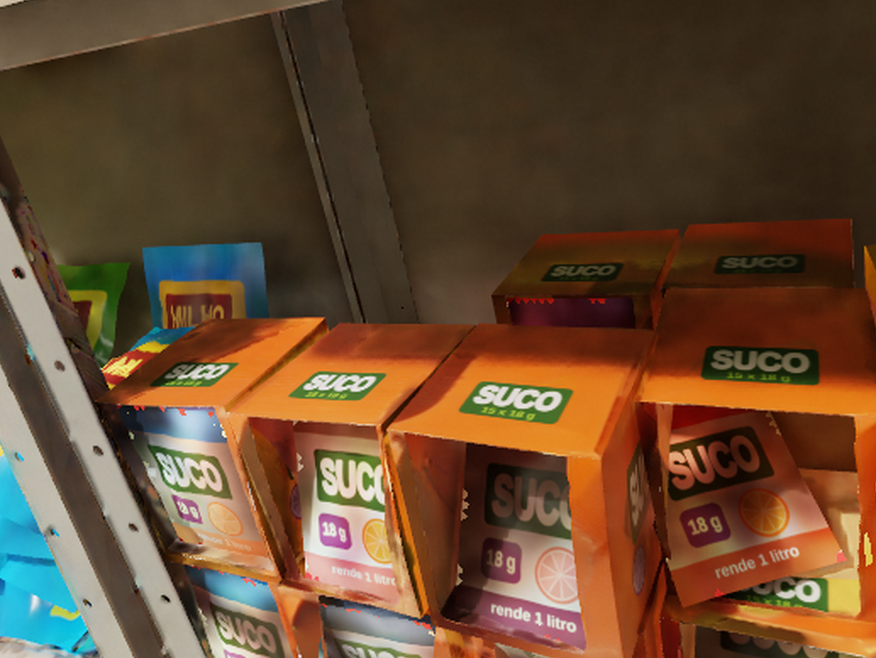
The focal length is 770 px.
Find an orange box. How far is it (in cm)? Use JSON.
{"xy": [199, 440], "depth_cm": 38.0}
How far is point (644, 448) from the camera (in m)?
0.314
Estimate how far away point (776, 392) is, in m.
0.295
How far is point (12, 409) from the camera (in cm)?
39.3
